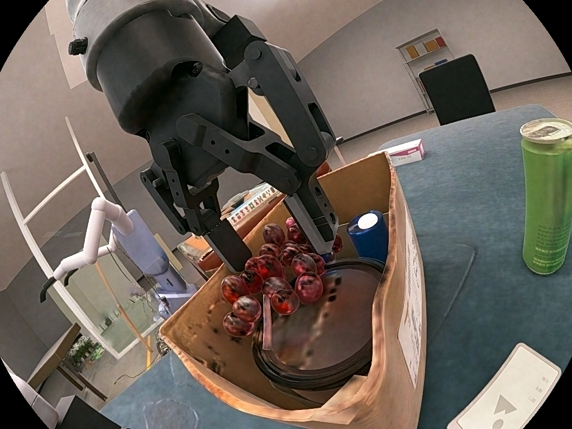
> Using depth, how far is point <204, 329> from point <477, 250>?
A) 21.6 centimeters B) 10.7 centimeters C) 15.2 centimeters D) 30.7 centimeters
D
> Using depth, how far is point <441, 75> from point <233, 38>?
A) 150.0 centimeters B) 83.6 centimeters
A
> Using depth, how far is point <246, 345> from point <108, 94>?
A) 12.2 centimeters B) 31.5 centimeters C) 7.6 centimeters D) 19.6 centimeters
D
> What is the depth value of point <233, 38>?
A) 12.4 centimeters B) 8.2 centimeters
A
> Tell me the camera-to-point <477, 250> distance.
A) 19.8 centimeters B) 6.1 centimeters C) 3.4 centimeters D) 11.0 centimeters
A
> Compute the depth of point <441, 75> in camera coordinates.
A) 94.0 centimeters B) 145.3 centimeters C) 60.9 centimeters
A
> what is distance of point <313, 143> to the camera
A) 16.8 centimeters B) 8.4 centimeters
B
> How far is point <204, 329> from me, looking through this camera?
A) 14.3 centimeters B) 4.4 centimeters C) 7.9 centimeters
A
